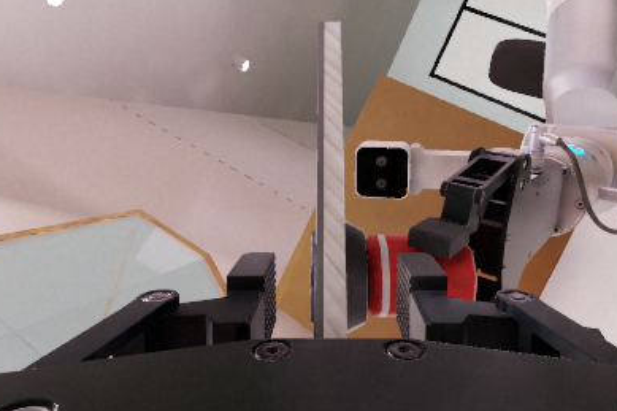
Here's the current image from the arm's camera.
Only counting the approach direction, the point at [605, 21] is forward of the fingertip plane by 309 mm.
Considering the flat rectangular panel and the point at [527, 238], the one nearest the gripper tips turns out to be the flat rectangular panel.
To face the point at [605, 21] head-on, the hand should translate 248 mm right and 138 mm up.
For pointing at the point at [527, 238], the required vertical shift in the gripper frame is down.
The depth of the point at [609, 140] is 343 mm.
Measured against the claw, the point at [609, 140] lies right.
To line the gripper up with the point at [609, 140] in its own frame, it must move 31 mm up.
